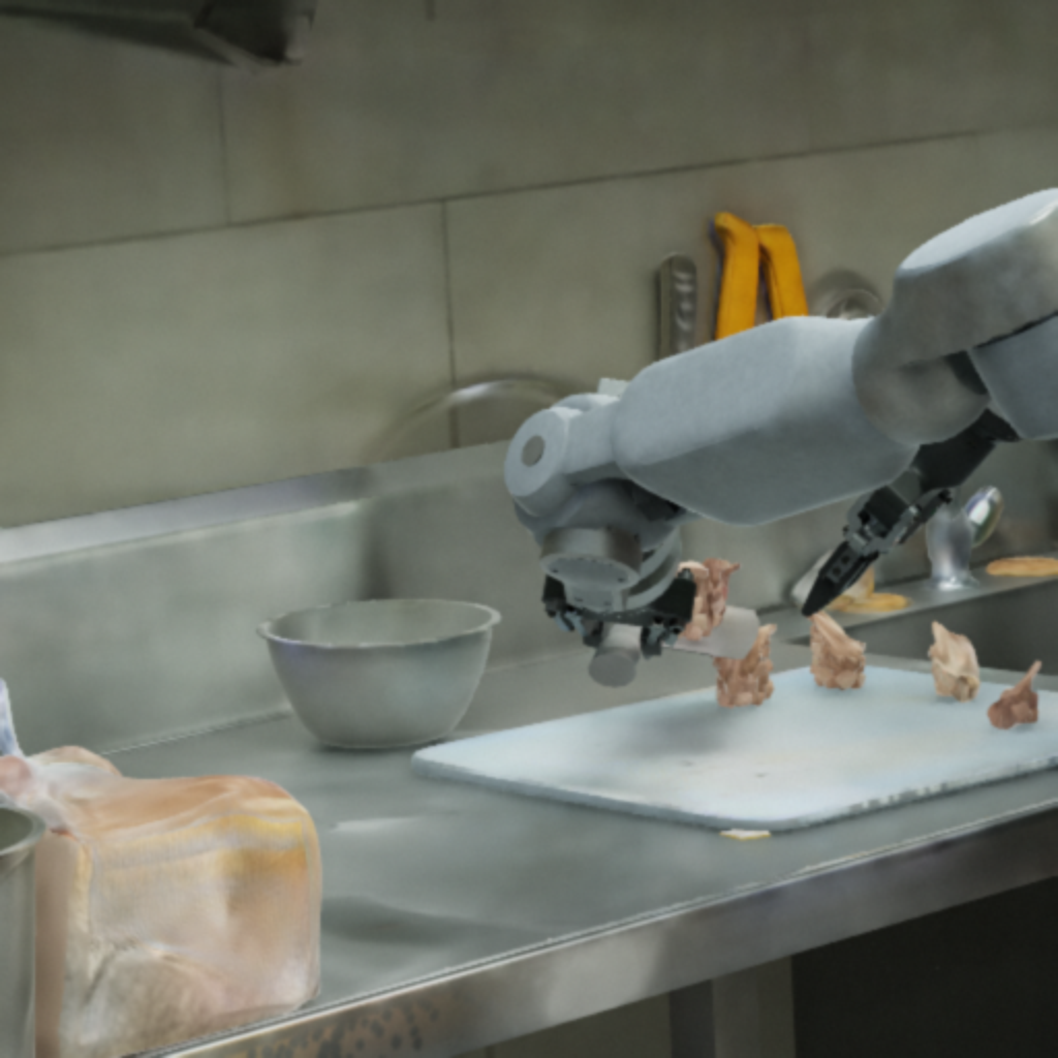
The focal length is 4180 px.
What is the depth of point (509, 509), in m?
3.106
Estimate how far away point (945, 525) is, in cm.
335.5
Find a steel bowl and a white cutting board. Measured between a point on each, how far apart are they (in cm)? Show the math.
Steel bowl: pixel (339, 689), depth ≈ 280.8 cm
White cutting board: pixel (901, 726), depth ≈ 275.8 cm
Offset across the image ≈ 37.4 cm
Depth offset = 280.8 - 275.8 = 5.0 cm
Straight-line distance = √(offset across the image² + depth offset²) = √(37.4² + 5.0²) = 37.7 cm
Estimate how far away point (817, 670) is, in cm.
290.6
